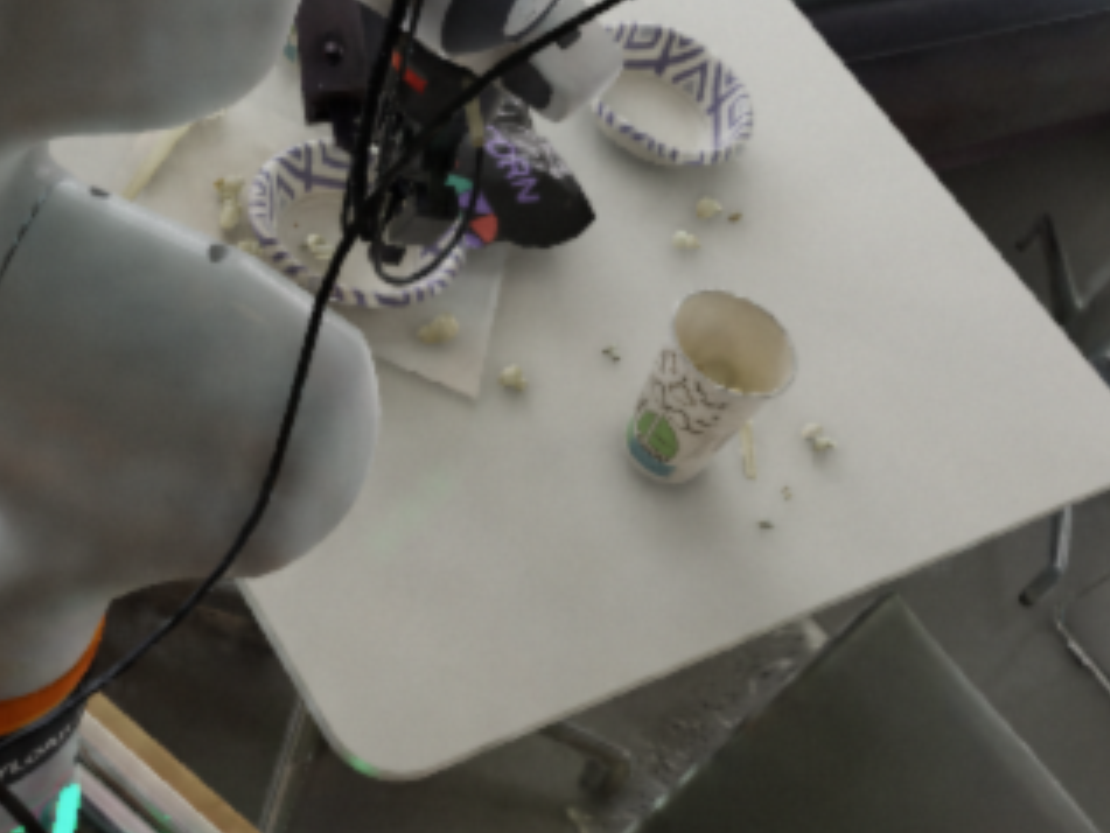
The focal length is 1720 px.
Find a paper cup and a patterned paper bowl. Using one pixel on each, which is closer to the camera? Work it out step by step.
Paper cup: at (691, 435), depth ~ 112.5 cm
Patterned paper bowl: at (674, 124), depth ~ 138.4 cm
Compare the depths: 112.5 < 138.4
Closer: paper cup
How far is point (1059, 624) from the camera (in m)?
2.282
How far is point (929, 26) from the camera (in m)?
2.182
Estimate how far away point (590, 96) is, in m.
0.942
